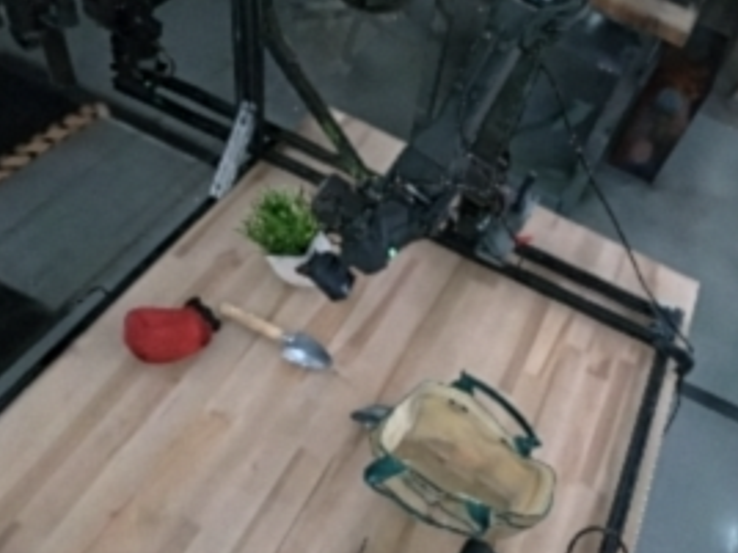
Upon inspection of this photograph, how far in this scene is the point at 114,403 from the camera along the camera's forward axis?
791 millimetres

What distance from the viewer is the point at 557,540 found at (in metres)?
0.710

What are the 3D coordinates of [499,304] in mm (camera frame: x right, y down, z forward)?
(212, 47, 940)

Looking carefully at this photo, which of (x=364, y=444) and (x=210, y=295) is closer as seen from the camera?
(x=364, y=444)

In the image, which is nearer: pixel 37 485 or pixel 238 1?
pixel 37 485

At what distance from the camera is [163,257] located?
36.92 inches

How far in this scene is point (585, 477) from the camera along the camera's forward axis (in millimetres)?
766

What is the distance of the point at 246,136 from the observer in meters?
0.997

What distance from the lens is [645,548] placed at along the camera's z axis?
154.3cm

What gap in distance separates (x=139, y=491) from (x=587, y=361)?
63.4 centimetres

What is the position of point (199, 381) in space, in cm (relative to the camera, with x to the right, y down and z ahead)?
(-21.2, 14.2, 81.8)

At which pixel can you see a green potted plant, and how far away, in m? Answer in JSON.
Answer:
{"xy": [279, 215], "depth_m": 0.860}

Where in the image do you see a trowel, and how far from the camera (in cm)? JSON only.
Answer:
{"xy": [309, 356], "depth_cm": 84.4}

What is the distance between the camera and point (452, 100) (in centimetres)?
69.8

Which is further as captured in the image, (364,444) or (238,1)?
(238,1)

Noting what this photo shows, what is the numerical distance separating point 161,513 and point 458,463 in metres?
0.359

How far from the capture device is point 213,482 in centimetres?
73.5

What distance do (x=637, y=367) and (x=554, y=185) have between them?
1680 mm

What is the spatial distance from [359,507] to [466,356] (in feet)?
0.897
